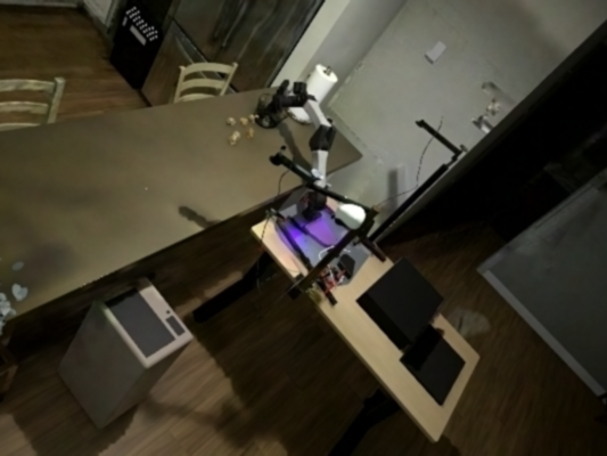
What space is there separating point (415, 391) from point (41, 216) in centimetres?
162.6

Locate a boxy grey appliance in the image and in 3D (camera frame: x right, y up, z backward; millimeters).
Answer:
[138,356], at (-595, -462, -1806)

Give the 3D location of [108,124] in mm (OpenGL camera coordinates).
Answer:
(-782, 413, -2007)

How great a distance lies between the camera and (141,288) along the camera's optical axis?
1987 mm

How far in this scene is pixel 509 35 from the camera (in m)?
2.966

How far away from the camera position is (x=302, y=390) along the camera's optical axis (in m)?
2.874

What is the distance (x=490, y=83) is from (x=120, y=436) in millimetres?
2785

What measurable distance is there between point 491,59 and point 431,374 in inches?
75.44

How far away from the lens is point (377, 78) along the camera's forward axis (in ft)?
11.383

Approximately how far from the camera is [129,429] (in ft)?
7.278

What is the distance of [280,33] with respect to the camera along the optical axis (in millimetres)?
2916

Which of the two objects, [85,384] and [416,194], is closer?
[85,384]

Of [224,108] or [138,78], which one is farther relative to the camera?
[138,78]

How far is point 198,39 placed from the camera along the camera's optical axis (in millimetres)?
3235

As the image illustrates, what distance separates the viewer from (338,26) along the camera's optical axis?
2855mm

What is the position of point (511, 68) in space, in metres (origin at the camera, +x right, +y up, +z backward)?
(1.230, 0.938, -3.011)

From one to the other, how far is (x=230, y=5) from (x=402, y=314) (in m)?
2.070

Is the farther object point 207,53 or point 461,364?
point 207,53

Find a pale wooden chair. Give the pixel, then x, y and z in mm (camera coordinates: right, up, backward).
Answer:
(223, 87), at (-458, 807, -2888)
